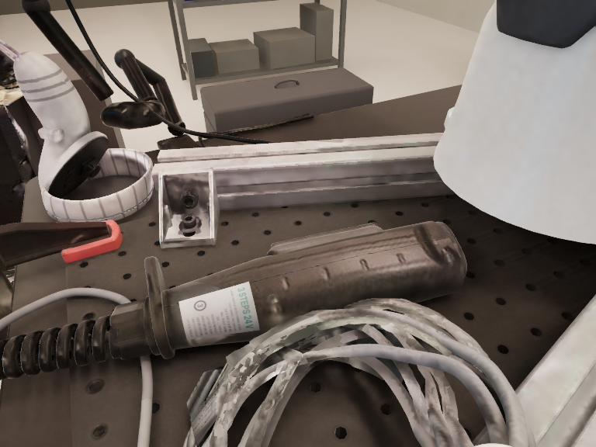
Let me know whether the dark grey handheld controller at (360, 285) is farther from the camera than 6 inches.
yes
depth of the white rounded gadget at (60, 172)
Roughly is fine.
Somewhere near 13 inches.
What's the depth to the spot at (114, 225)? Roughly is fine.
It's 12 inches away.
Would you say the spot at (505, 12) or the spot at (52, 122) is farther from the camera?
The spot at (52, 122) is further away.
